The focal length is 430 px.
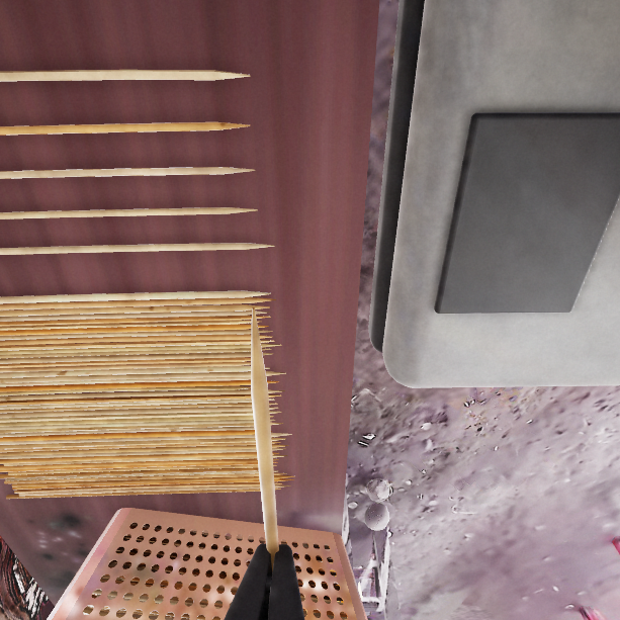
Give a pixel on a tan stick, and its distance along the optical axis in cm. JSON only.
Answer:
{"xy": [263, 462], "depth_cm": 8.0}

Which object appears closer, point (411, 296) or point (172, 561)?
point (172, 561)

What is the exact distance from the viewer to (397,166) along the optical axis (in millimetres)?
472

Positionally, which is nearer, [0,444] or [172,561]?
[0,444]

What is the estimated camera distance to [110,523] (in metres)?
0.373

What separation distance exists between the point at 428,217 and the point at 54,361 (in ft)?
1.096

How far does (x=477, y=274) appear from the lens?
1.431ft

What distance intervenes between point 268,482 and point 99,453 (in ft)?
1.016

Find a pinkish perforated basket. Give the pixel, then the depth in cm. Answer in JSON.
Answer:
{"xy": [86, 580], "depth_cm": 32.6}

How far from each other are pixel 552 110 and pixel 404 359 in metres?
0.289

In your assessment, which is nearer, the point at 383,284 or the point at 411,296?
the point at 411,296

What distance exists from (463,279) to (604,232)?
13.5 cm

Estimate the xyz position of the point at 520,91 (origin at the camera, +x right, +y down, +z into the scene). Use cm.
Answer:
(17.0, -17.6, 34.9)

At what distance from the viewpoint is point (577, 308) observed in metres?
0.471

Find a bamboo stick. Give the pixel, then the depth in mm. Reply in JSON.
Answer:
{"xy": [112, 394], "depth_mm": 303}

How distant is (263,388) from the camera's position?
70 mm

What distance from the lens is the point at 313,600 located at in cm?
36.2

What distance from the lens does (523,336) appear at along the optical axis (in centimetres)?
49.1

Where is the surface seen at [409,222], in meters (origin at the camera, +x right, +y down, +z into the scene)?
(0.100, -0.089, 0.435)

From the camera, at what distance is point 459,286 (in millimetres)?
444
